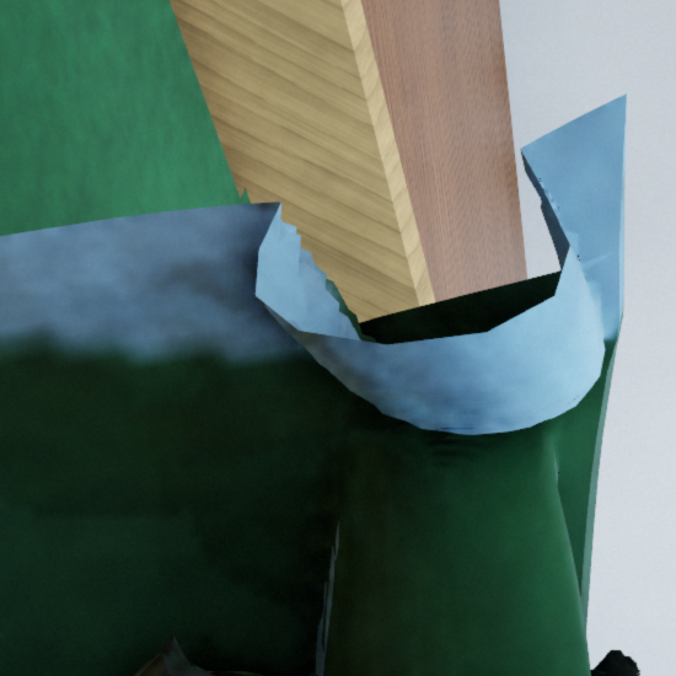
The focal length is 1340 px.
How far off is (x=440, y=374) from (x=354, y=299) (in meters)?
0.188

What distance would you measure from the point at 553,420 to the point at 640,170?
15.42 inches

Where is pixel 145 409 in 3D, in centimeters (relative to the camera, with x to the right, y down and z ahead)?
(-0.9, 0.4, 6.5)

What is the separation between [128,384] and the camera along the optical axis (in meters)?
0.064

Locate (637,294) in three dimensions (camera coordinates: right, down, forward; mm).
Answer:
(102, -15, 458)

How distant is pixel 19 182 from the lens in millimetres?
149

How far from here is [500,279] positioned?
0.436 metres

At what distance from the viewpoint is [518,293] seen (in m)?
0.068

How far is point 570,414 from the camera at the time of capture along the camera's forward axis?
0.065 metres

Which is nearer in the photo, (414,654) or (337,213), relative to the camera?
(414,654)

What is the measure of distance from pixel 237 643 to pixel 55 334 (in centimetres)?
1.9

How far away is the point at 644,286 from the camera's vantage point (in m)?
0.456

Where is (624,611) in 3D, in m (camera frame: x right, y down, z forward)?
(0.108, 0.103, 0.506)

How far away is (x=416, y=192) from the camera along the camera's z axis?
13.99 inches

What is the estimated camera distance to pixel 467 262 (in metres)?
0.400

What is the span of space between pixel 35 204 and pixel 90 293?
0.303ft

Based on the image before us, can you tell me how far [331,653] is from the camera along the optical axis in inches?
2.39

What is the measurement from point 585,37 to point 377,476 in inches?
15.40
